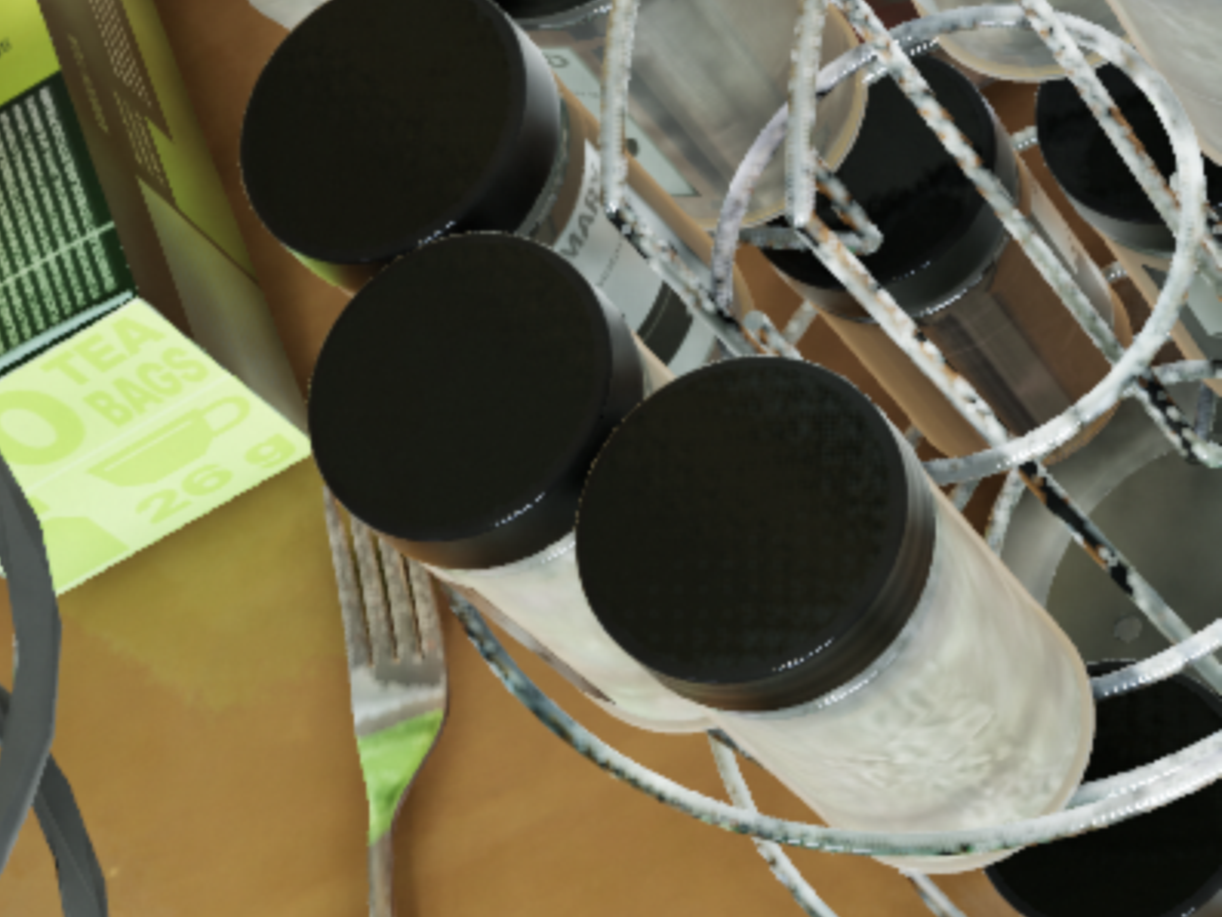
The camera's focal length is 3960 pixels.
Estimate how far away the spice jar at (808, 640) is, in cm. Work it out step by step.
Actual size ≈ 4.3 cm
Edges: (712, 719), (963, 514)
Size in the image = √((963 - 712)² + (719 - 514)²) = 324 px
Distance from the camera = focal length × actual size / size in the image = 3960 × 4.3 / 324 = 52.6 cm
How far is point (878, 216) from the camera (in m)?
0.658
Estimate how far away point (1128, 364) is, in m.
0.549
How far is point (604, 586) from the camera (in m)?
0.508
